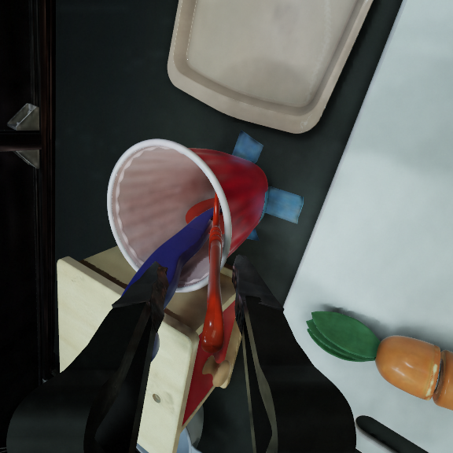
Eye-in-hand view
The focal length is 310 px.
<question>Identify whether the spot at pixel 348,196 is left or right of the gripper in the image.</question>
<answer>Right</answer>
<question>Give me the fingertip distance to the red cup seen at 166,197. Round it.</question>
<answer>12 cm</answer>
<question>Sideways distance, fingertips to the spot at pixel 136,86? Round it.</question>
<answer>8 cm left</answer>
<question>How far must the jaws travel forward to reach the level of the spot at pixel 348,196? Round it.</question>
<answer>9 cm</answer>
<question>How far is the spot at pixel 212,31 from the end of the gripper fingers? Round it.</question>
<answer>21 cm</answer>
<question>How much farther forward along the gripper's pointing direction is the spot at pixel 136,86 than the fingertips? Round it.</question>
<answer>23 cm</answer>
